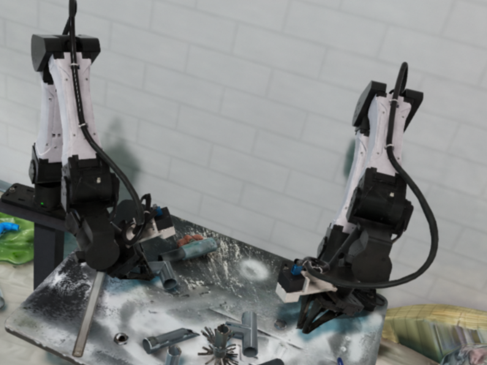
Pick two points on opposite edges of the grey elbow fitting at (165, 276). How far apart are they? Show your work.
Real size: about 5.6 cm
Edges: (158, 261), (171, 288)
Apparent size = sqrt((171 - 158)^2 + (288 - 261)^2) = 30 px
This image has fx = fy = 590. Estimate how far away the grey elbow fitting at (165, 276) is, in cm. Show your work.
Distance = focal length * real size / apparent size = 590 * 5.6 / 30 = 110.1 cm
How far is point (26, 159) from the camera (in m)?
1.75
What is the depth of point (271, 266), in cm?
123.6
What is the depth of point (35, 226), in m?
1.29
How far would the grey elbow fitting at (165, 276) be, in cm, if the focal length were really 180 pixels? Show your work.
Distance = focal length * real size / apparent size = 180 * 5.6 / 30 = 33.6 cm
